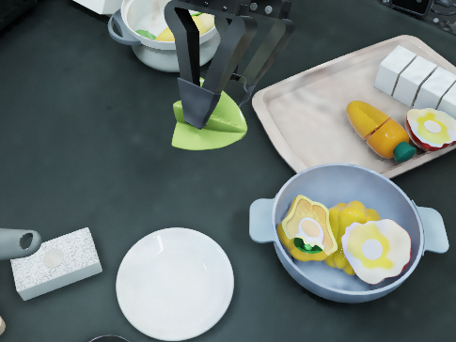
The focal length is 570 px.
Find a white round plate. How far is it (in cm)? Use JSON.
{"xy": [172, 263], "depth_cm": 50.5}
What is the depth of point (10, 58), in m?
0.68
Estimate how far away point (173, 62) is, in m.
0.63
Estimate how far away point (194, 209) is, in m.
0.54
